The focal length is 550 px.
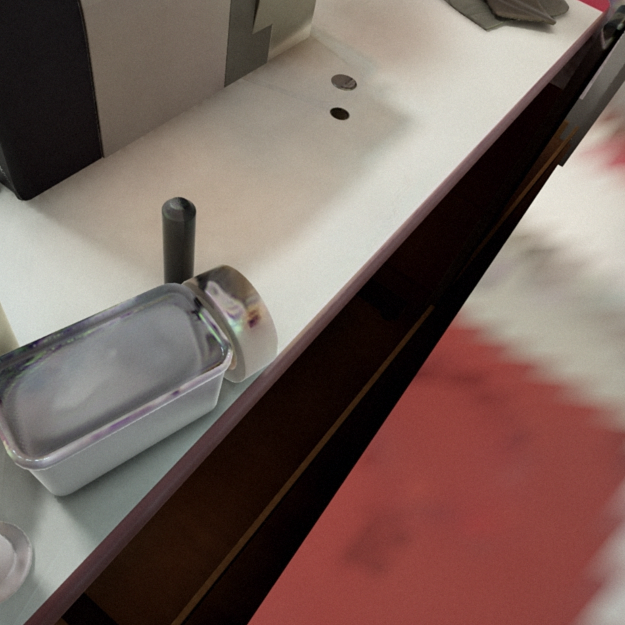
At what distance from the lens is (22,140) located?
0.364 meters

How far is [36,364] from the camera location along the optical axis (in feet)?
0.877

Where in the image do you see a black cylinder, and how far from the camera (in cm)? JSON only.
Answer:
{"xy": [185, 223], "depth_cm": 30.1}

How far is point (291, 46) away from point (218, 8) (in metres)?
0.151

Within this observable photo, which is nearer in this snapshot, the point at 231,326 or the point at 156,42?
the point at 231,326

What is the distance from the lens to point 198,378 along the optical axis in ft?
0.915

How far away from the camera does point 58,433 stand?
0.824 ft

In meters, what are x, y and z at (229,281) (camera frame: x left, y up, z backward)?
(0.047, 0.017, -0.310)

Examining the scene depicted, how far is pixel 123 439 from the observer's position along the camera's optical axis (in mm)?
278

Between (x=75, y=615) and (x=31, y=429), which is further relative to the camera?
(x=75, y=615)

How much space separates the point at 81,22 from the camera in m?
0.351

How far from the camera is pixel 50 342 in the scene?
0.274 meters

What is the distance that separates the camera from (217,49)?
48.0 centimetres

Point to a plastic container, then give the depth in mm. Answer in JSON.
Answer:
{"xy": [96, 420], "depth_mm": 258}

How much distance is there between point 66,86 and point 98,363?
209mm

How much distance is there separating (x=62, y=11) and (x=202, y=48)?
0.476ft

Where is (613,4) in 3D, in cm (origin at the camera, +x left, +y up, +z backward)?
(-46.1, 47.2, -85.0)

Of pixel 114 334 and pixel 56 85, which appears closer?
pixel 114 334

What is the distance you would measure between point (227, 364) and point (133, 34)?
0.260m
